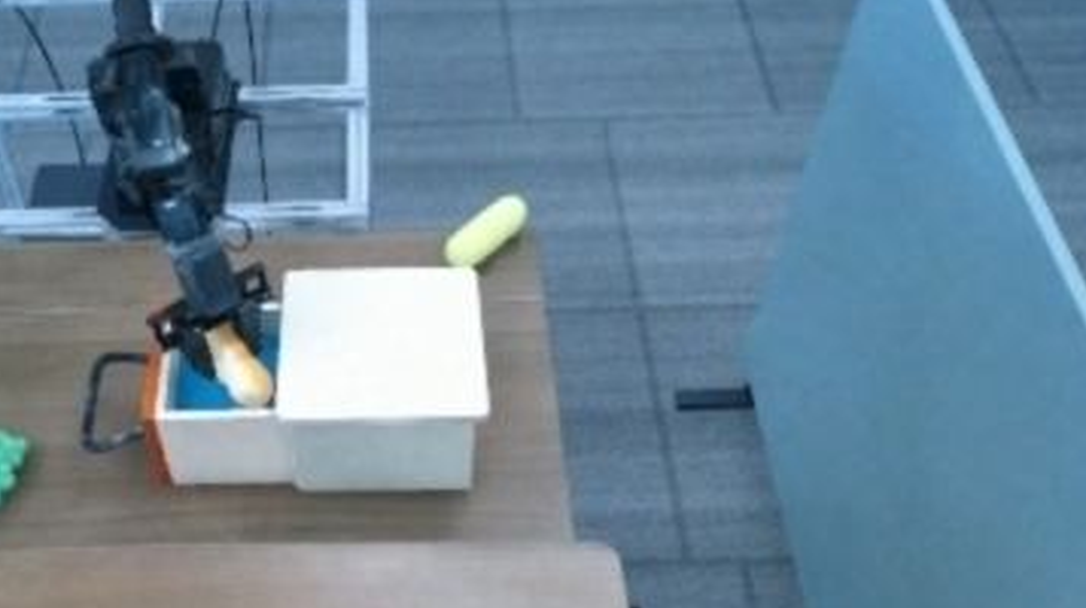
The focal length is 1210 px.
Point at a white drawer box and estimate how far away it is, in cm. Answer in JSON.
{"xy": [415, 375], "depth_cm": 89.5}
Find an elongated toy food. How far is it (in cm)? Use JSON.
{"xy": [244, 369], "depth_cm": 90.6}
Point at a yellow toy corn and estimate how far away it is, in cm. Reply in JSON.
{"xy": [494, 226], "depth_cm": 109.4}
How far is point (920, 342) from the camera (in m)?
1.27
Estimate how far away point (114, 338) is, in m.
1.07
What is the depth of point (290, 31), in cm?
253.8
